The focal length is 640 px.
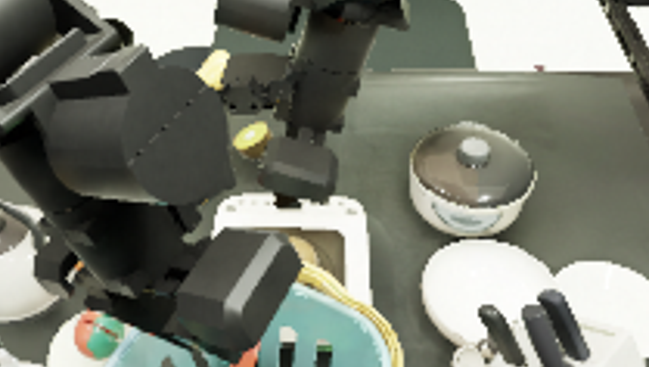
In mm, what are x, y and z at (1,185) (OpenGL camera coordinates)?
(-403, -3, -742)

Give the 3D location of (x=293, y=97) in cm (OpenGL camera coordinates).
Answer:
(-3.0, 7.4, -55.6)

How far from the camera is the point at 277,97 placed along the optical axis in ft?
1.806

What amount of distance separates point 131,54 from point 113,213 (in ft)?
0.358

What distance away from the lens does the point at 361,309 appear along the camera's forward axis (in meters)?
0.501

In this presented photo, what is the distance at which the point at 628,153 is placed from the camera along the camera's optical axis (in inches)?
31.40

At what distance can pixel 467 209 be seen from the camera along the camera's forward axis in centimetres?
66.3

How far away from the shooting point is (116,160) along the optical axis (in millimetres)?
239

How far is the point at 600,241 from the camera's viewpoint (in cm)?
71.4

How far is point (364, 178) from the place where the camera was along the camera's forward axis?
76.3 cm

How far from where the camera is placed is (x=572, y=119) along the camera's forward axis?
83.5cm

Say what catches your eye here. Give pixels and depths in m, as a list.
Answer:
- black handled knife [566,318]: 0.462 m

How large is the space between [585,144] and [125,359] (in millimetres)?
576
